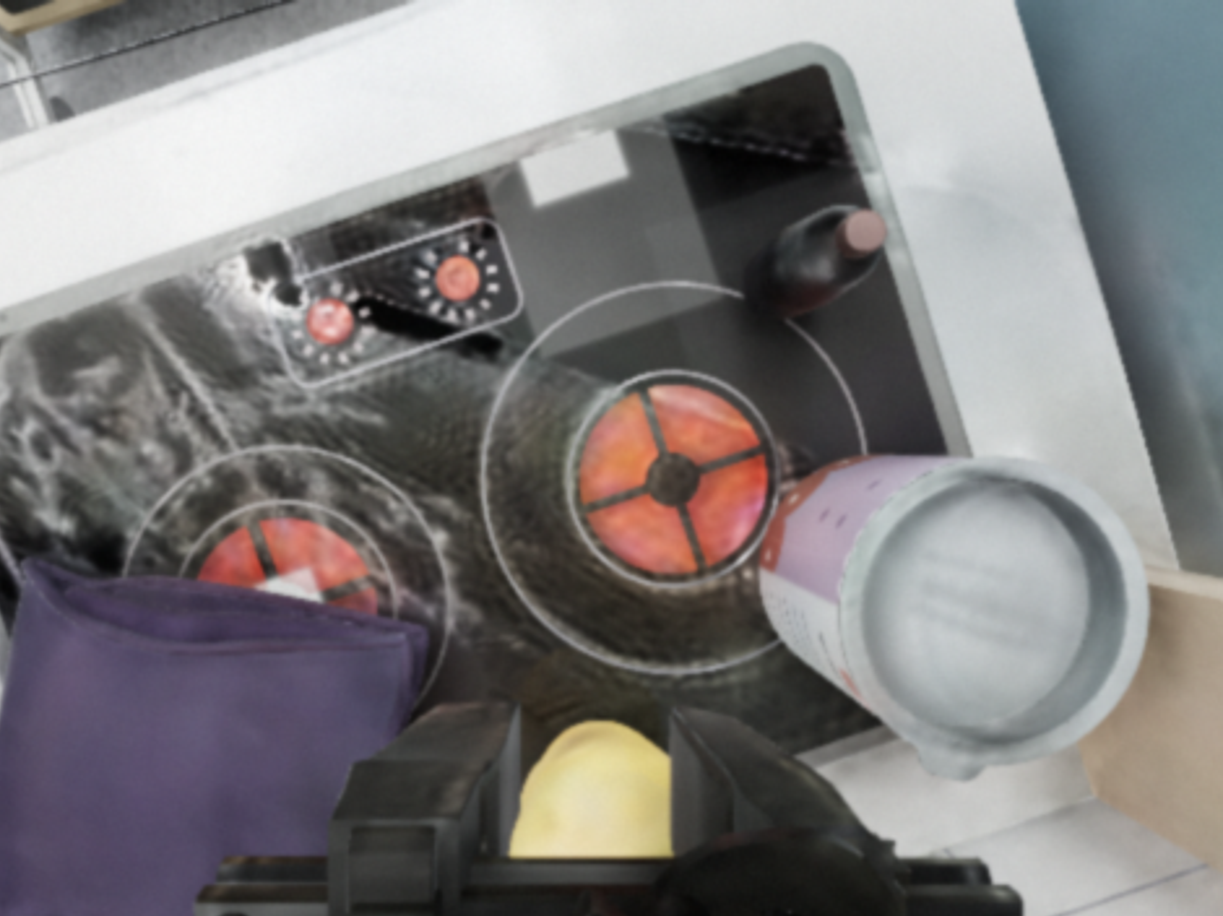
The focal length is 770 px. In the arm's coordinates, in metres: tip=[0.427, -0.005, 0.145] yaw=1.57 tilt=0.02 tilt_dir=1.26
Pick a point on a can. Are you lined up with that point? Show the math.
Can: pixel (867, 560)
Where the gripper would land: (563, 653)
Gap right in the picture ≈ 0.059 m
Gap up in the picture ≈ 0.034 m
Picture right, in the arm's axes = (cos(yaw), sin(yaw)) = (cos(1.57), sin(1.57)) = (0.001, 1.000)
Picture up, in the arm's axes = (-sin(yaw), cos(yaw)) = (-1.000, 0.001)
Move = gap right · picture right + gap up · picture up = 0.059 · (0.001, 1.000) + 0.034 · (-1.000, 0.001) = (-0.034, 0.059) m
Target = tip + move = (0.427, -0.005) + (-0.034, 0.059) = (0.393, 0.054) m
Length of the move = √((-0.034)² + 0.059²) = 0.068 m
Lined up (within 0.02 m)? 0.068 ≥ 0.02, so no
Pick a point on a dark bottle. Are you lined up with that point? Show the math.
Dark bottle: pixel (826, 245)
Where the gripper would land: (563, 653)
Gap right in the picture ≈ 0.053 m
Gap up in the picture ≈ 0.099 m
Picture right, in the arm's axes = (cos(yaw), sin(yaw)) = (cos(1.57), sin(1.57)) = (0.001, 1.000)
Picture up, in the arm's axes = (-sin(yaw), cos(yaw)) = (-1.000, 0.001)
Move = gap right · picture right + gap up · picture up = 0.053 · (0.001, 1.000) + 0.099 · (-1.000, 0.001) = (-0.099, 0.053) m
Target = tip + move = (0.427, -0.005) + (-0.099, 0.053) = (0.328, 0.048) m
Length of the move = √((-0.099)² + 0.053²) = 0.112 m
Lined up (within 0.02 m)? 0.112 ≥ 0.02, so no
